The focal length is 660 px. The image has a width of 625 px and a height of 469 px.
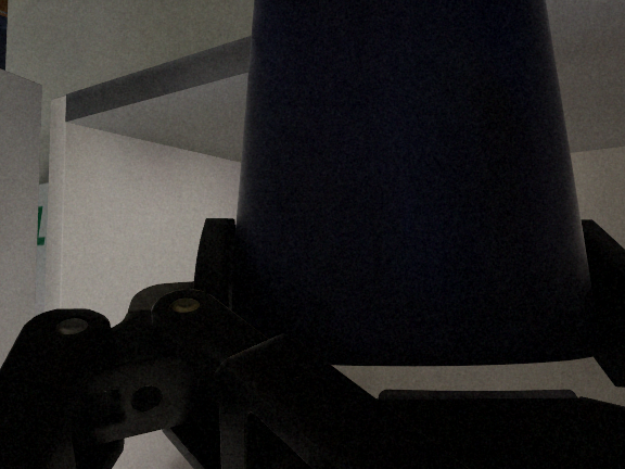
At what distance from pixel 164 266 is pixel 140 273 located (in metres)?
0.02

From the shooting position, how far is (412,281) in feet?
0.38

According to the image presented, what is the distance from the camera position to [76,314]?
0.11m

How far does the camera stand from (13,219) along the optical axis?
0.37 metres

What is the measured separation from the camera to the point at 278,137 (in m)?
0.13

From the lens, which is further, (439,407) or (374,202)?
(374,202)

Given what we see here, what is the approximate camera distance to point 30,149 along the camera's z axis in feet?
1.26

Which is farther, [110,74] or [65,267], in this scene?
[110,74]

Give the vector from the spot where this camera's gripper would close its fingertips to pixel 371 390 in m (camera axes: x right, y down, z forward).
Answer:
(0.034, 0.141, 0.431)

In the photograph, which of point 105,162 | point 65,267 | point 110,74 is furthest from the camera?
point 110,74

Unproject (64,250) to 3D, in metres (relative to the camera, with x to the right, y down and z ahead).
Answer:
(-0.154, 0.010, 0.402)

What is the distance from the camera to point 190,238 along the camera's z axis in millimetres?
490

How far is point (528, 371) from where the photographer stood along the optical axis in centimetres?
52.3

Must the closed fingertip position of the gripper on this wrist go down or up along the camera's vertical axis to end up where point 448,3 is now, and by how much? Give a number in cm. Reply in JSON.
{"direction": "up", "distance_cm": 4.4}

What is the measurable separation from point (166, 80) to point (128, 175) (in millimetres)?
112

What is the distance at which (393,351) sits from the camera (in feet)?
0.37

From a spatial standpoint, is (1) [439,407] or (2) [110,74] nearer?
(1) [439,407]

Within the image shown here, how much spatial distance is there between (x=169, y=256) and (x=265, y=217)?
355 millimetres

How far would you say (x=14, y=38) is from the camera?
1.03 meters

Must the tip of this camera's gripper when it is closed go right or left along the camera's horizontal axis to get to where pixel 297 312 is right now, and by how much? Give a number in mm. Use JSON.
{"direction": "left", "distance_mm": 22}

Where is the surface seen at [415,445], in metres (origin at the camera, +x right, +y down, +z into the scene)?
(0.012, 0.025, 0.079)

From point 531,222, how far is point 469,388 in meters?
0.46

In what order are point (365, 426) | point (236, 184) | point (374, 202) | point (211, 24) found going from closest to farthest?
point (365, 426) < point (374, 202) < point (236, 184) < point (211, 24)

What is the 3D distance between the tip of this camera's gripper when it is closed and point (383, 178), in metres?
0.05

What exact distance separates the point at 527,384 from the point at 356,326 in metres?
0.45

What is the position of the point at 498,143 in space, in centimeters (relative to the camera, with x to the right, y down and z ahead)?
(3.4, -1.7, 12.2)
